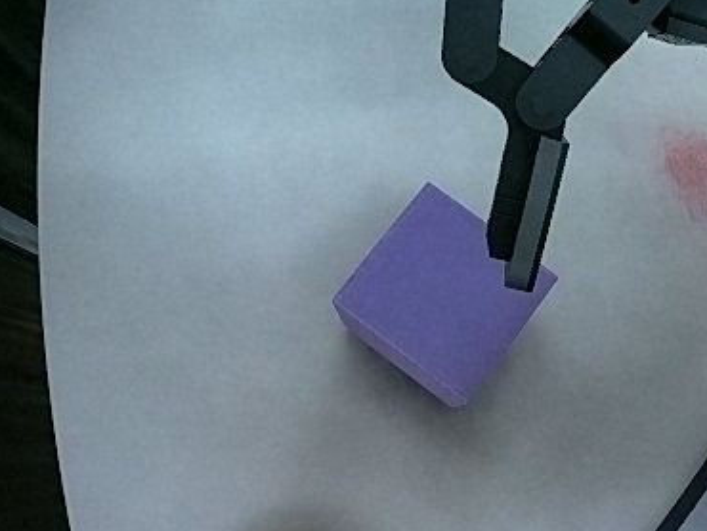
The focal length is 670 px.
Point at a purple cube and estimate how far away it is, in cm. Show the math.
Pixel: (453, 316)
Edge pixels: (374, 244), (509, 345)
Apparent span = √((509 - 374)² + (345 - 244)²) = 169 px
Actual span ≈ 7.0 cm
Distance from the camera = focal length · actual span / apparent span = 670 · 7.0 / 169 = 27.8 cm
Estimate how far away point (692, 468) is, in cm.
33.2
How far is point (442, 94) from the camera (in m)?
0.36
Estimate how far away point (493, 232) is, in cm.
15.5
